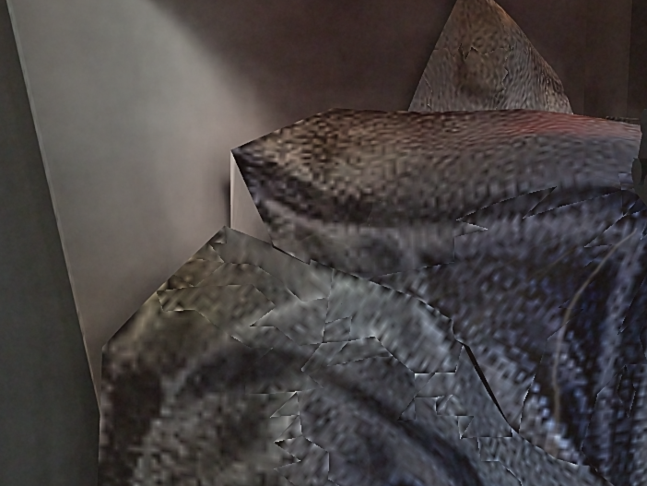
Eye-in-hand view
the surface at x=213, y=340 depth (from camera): 19 cm
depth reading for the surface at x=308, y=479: 18 cm
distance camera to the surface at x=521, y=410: 20 cm
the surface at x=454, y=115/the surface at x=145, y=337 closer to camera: the surface at x=145, y=337
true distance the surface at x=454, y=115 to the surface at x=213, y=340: 9 cm
